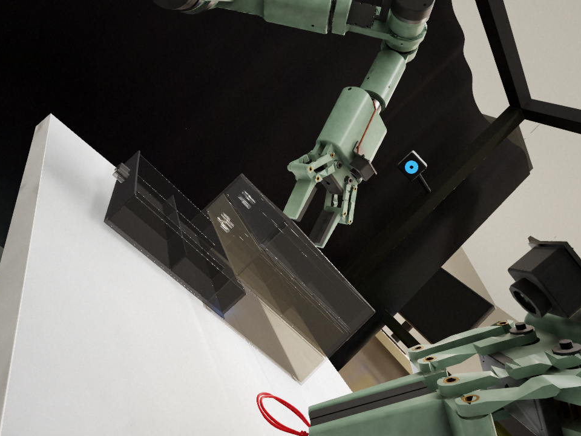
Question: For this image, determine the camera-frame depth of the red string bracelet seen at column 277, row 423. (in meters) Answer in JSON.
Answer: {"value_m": 0.19}

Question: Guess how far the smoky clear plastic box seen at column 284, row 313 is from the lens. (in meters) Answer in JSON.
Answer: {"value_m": 0.40}

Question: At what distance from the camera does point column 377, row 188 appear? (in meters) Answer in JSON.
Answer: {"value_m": 1.89}

